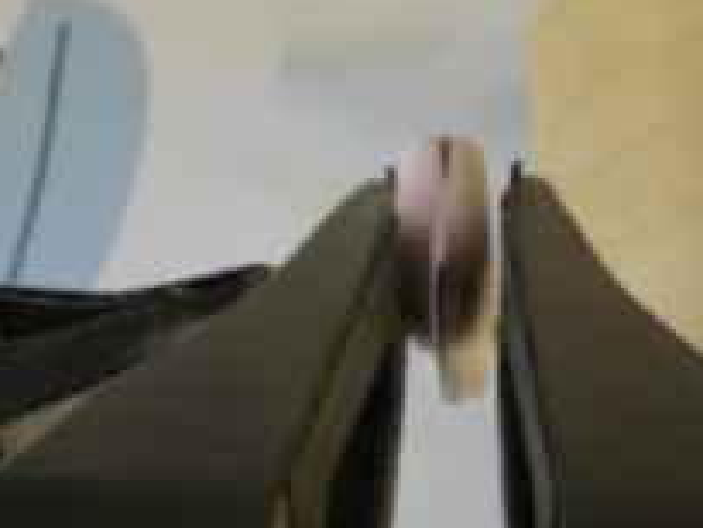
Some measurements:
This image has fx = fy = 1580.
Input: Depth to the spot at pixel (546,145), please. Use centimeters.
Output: 63.4 cm.
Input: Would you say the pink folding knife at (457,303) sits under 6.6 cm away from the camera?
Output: No.
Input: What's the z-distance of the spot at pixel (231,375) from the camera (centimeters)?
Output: 11.1 cm.
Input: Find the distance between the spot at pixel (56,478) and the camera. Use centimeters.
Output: 9.6 cm.
